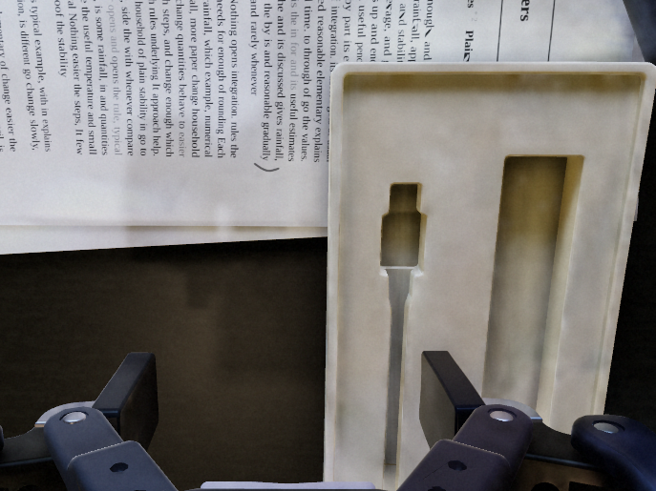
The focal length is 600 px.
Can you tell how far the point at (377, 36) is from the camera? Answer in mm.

187 millimeters

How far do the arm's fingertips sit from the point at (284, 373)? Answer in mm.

42 millimeters

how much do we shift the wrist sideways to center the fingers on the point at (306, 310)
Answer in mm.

right: 6 millimeters

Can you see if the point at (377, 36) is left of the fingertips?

no

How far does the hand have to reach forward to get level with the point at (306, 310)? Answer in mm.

37 millimeters

